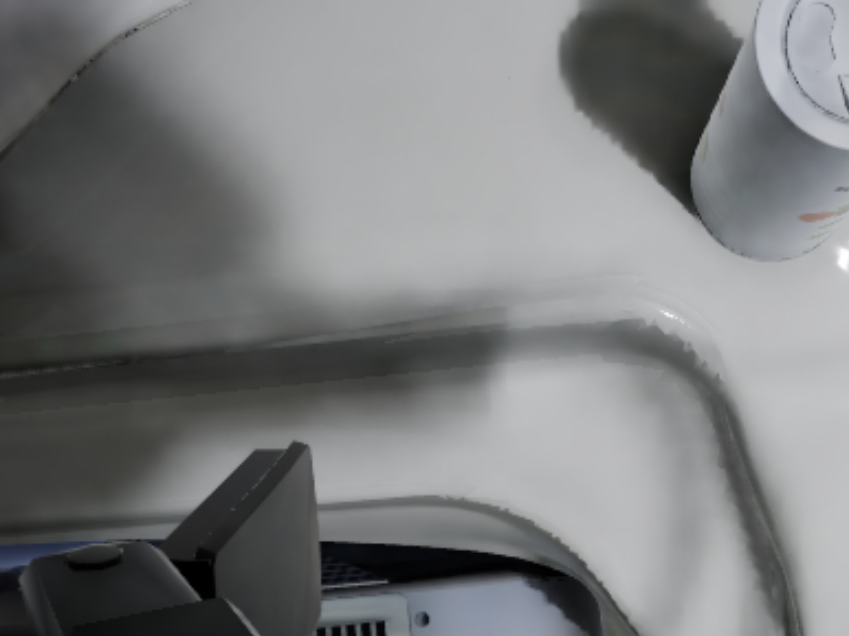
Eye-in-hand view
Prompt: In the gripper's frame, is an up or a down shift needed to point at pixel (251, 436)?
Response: Down.

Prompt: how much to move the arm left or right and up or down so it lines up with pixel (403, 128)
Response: Left: 47 mm / up: 39 mm.

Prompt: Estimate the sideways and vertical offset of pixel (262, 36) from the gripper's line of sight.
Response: Left: 83 mm / up: 61 mm.

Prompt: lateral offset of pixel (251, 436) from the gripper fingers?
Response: Left: 91 mm.

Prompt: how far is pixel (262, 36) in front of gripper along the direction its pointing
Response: Around 187 mm.

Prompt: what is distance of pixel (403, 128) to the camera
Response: Around 314 mm.

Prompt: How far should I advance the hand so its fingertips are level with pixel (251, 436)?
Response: Around 179 mm.

